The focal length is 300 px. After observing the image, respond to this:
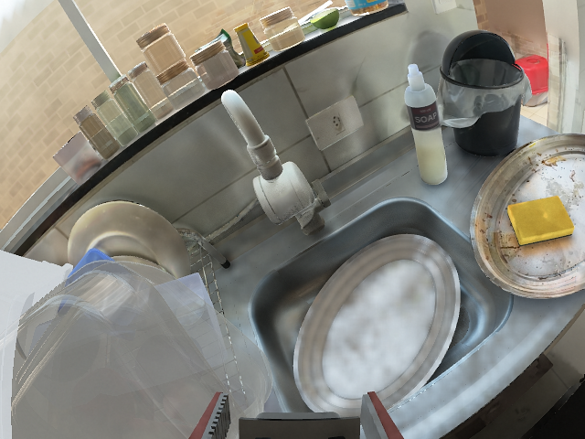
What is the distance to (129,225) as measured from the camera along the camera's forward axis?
49.0 centimetres

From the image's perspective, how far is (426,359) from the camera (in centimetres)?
45.7

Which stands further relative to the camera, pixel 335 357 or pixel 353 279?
pixel 353 279

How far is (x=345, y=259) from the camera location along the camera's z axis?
668 millimetres

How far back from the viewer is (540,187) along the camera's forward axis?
0.459 m

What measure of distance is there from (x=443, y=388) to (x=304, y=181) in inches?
15.88

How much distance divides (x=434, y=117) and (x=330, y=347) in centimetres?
48.3

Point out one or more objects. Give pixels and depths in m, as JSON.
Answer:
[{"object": "black waste bin", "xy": [495, 120], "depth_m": 0.501}, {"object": "green jar", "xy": [139, 115], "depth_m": 0.495}, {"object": "short wide jar", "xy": [218, 69], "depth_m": 0.466}, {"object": "dish rack", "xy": [218, 258], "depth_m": 0.647}]

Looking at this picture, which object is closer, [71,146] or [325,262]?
[71,146]

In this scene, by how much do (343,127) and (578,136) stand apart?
22.17 inches

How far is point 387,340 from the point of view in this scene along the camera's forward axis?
527mm

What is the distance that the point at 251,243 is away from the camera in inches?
27.28

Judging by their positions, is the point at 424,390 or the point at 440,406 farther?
the point at 424,390

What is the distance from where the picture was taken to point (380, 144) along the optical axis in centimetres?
68.1

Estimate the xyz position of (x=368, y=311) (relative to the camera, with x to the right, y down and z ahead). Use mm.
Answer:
(156, 187, 586)

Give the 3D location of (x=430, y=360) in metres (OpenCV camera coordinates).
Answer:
(0.239, 0.245, 0.450)

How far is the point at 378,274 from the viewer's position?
0.635m

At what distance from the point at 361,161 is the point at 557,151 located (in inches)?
18.58
